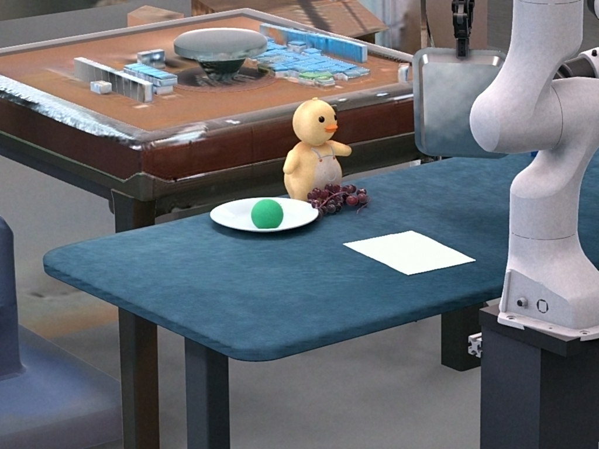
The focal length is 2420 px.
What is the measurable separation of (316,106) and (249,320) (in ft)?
2.313

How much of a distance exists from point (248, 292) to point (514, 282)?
49.1 cm

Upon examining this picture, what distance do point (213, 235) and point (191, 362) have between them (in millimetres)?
298

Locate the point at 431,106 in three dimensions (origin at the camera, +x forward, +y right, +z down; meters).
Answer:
(4.494, 0.245, -0.219)

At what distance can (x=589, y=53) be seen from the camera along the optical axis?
450.9 cm

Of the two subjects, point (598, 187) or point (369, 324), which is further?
point (598, 187)

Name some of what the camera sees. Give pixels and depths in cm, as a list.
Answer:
- green ball (262, 219): 444.3 cm
- white rectangular sheet (416, 248): 437.1 cm
- yellow plush toy (303, 177): 461.3 cm

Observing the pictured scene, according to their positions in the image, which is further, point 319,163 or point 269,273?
point 319,163

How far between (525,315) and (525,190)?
0.207m

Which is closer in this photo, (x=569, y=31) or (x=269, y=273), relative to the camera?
(x=569, y=31)

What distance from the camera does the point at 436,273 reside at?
423.9 cm

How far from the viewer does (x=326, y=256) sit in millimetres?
4334

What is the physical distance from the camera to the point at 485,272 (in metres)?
4.239

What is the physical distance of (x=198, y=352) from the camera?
166.99 inches

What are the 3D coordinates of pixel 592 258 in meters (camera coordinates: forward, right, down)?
(4.321, 0.524, 0.061)

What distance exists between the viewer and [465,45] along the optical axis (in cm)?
439.6

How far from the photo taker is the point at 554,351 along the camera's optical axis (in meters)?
3.856

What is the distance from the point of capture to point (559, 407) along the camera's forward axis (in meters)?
3.964
